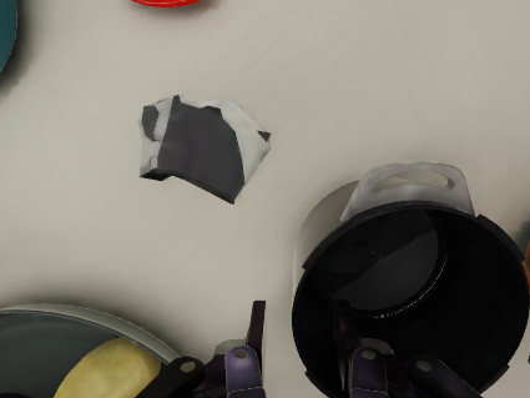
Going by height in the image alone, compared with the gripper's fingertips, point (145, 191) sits higher.
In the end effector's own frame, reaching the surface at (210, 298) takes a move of 6.1 centimetres to the left, 3.3 centimetres down and 7.5 centimetres forward.
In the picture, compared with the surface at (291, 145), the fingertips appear lower.
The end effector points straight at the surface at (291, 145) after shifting 0.4 centimetres to the left and 7.5 centimetres up.
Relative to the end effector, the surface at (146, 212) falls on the left.
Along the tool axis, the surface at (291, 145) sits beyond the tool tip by 7.5 centimetres.
